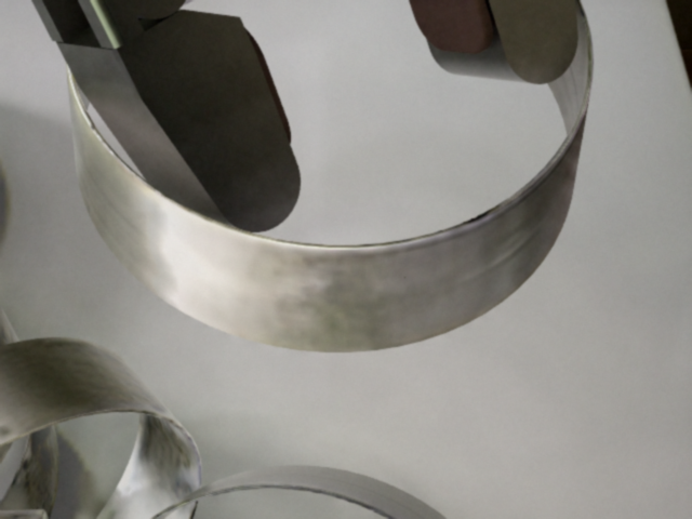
Is the spot at (112, 357) or is the silver ring mold at (480, 253) the farther one from the camera? the spot at (112, 357)
Would you say the spot at (135, 218) sits under 20 cm away from the camera? Reply YES or NO. NO
How far away from the viewer does the spot at (168, 132) sit? ~43.3 cm
What distance is there between the spot at (374, 278) and the silver ring mold at (480, 253)? ~2.5 cm
How far is the spot at (135, 218) away from the spot at (396, 280)? ~6.0 cm
I'd like to know the distance between the spot at (137, 112) and the spot at (218, 291). ~4.4 cm
